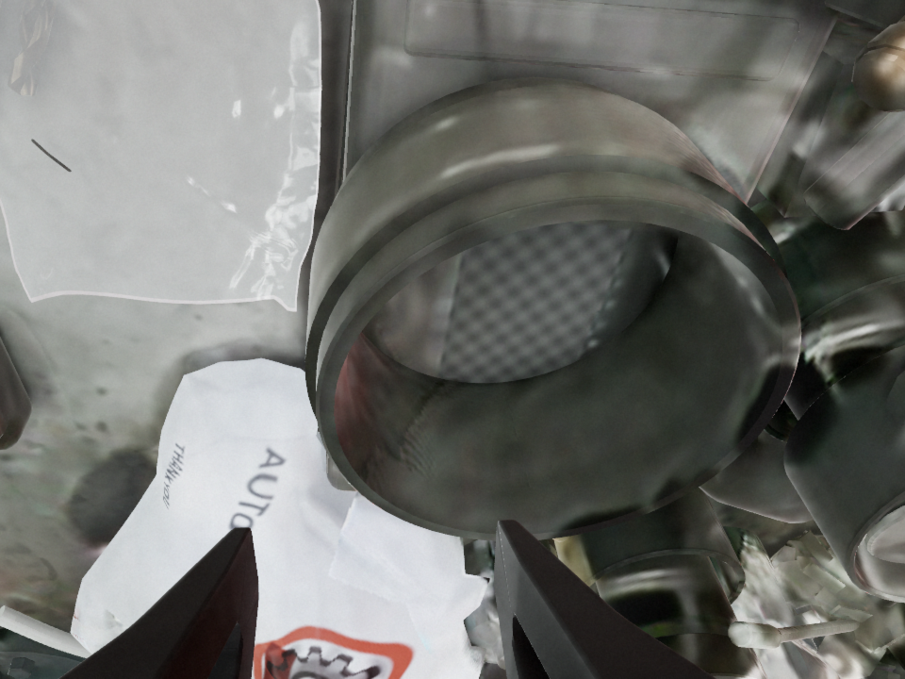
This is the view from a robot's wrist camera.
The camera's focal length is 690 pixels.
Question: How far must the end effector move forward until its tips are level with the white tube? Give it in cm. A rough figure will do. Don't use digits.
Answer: twenty-two centimetres

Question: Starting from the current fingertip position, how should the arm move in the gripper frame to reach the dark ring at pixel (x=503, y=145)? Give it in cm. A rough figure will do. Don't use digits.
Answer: right: three centimetres, up: five centimetres and forward: six centimetres

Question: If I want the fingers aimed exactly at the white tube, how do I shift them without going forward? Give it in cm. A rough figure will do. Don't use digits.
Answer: left: twenty centimetres and down: twenty-seven centimetres

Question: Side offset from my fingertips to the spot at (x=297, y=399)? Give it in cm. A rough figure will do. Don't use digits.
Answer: left: three centimetres

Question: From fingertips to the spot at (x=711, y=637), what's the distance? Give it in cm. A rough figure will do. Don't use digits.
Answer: twenty-three centimetres

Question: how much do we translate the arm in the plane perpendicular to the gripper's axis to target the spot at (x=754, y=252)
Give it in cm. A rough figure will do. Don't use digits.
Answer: right: eight centimetres and up: four centimetres

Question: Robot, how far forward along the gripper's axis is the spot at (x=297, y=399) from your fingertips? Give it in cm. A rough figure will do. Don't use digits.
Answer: seventeen centimetres

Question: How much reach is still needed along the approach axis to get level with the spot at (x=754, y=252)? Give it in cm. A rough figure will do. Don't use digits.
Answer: five centimetres

